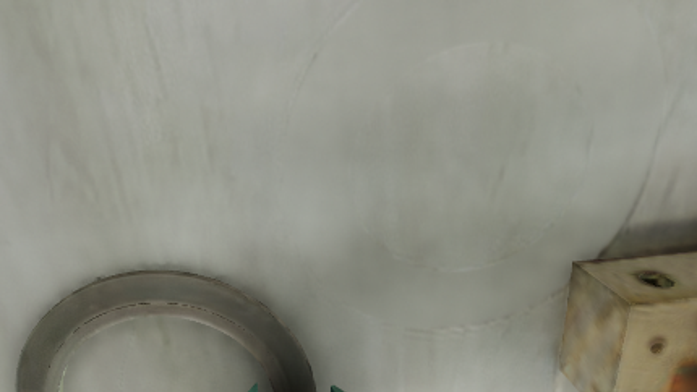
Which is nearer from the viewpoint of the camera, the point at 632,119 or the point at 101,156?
the point at 101,156

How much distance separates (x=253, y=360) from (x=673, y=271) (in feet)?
0.424

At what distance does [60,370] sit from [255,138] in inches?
3.94

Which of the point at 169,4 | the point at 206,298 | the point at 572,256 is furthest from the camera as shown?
the point at 572,256

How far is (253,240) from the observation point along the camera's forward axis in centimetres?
12.6

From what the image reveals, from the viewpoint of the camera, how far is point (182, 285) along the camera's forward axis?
121 millimetres

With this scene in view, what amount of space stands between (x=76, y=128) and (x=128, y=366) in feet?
0.265

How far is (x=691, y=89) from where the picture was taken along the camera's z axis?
0.142 meters

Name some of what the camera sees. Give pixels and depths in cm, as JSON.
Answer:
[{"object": "grey ring", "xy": [127, 295], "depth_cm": 11.8}]

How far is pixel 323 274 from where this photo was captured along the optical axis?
0.440 ft

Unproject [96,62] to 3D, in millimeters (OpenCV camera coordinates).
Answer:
(-67, -35, 102)

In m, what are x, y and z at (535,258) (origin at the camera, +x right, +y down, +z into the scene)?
(0.055, 0.020, 0.149)

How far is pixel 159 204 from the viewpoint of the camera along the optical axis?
0.380 ft

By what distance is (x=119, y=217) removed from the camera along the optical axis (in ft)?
0.374

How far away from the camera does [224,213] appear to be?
12.1 cm

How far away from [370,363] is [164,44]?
0.392ft

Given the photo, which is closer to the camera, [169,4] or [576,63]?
[169,4]

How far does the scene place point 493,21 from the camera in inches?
4.86
